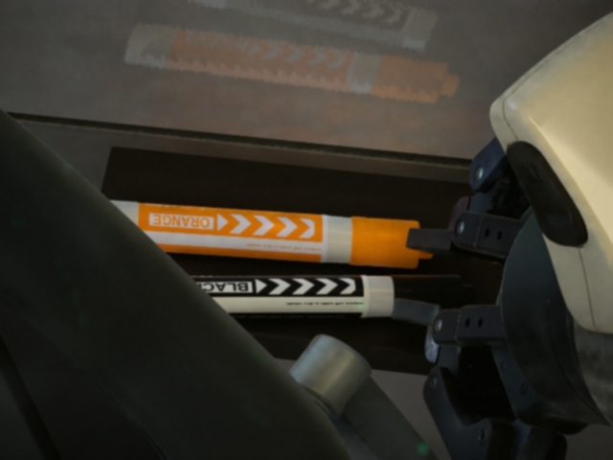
Q1. From this vantage point, how far off is the orange marker at column 197, row 228? Answer in inches. Format: JSON
A1. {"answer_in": 34.8}

Q2. Find the distance between pixel column 0, row 140 and the camera. Answer in inches. Format: JSON
A2. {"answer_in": 26.5}

Q3. closer to camera: pixel column 552, row 285 or pixel column 268, row 83? Format: JSON
A3. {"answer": "pixel column 552, row 285"}

Q4. Tell me how far into the scene pixel column 402, row 383 sits, measured from the camera. Answer in inches. Format: JSON
A4. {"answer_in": 43.3}

Q5. Report the depth value at pixel column 356, row 433. Answer in inches. Format: JSON
A5. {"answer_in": 31.8}

